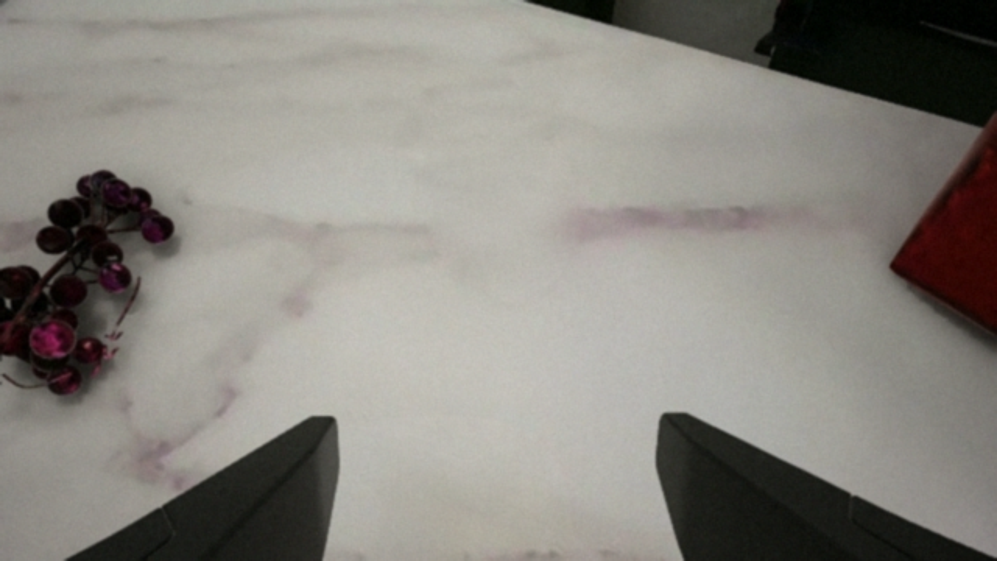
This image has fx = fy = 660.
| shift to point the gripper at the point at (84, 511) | Left: 202 mm; down: 154 mm |
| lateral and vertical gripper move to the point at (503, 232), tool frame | Right: 21 mm; down: 39 mm |
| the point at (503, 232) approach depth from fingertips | 335 mm |
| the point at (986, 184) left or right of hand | Right |
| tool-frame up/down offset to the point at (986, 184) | Up: 3 mm |
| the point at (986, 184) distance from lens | 367 mm |
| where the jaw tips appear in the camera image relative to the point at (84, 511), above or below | Above |
